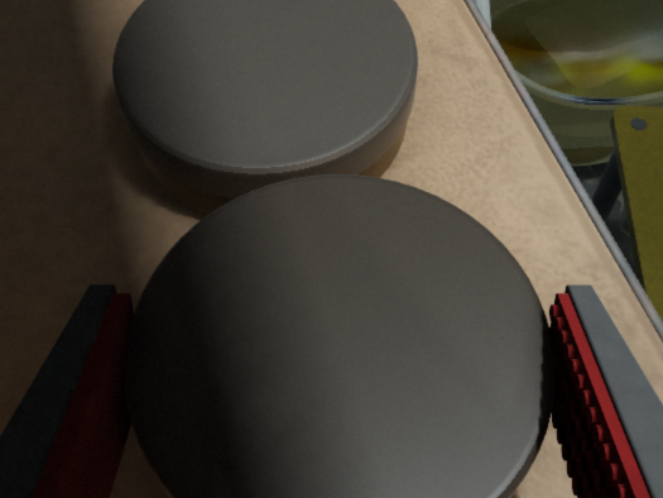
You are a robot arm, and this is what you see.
Query: How do the point at x=32, y=445 and the point at x=394, y=22 compare, which is closer to the camera?
Result: the point at x=32, y=445
Query: Tell me the distance from the camera to the point at x=66, y=422.
Result: 12.4 centimeters
Query: Let me know whether the point at x=447, y=454 is farther from the camera than 21 centimeters.
Result: no
Query: How far into the scene is the point at x=382, y=148, counting from the camera?
Result: 20.7 centimeters
Query: Of the two, the point at x=121, y=85 and the point at x=531, y=66, which one is farther back?
Result: the point at x=531, y=66
